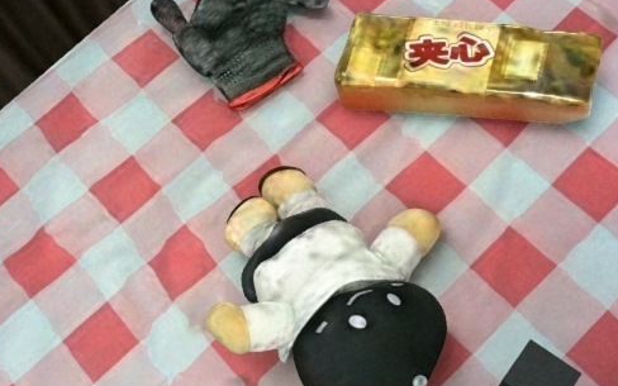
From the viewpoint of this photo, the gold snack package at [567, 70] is 0.516m away.
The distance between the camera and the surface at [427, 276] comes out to 0.525m.
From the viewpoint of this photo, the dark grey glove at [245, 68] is 0.592m away.
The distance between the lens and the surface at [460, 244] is 0.529m.
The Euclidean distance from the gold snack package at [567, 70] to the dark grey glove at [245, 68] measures 0.232m.
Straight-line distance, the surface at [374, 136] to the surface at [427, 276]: 0.111m.
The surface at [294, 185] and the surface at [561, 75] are 0.190m apart.
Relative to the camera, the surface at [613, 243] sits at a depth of 0.513m.
